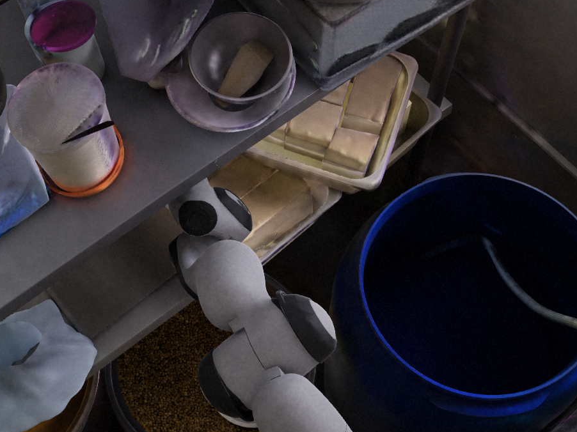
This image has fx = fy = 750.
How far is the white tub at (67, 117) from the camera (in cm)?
109.4
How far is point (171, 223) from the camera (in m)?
1.680
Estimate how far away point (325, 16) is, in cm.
118.5
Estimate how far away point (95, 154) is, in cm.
113.1
